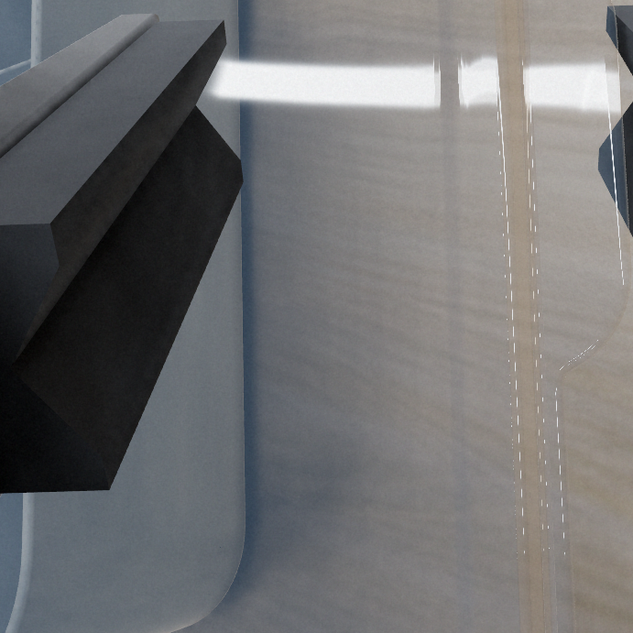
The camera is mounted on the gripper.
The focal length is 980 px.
**Question:** Determine whether point [605, 431] or point [31, 70] is closer to the camera.
**Answer:** point [31, 70]

**Question:** Say the depth of point [4, 425]. Round it.
**Answer:** 7 cm

**Question:** What's the depth of point [626, 583] in this frame? Round it.
**Answer:** 21 cm

**Question:** what is distance between point [626, 583] and point [31, 70]
Round it.
**Answer:** 17 cm

**Question:** I need to know if point [24, 176] is closer than 3.5 cm to the camera. (Y/N)
**Answer:** N

**Question:** How much distance separates the camera from point [156, 340]? Round it.
**Answer:** 8 cm

**Question:** I want to know how far point [198, 248] is from the camera. Round it.
**Answer:** 10 cm

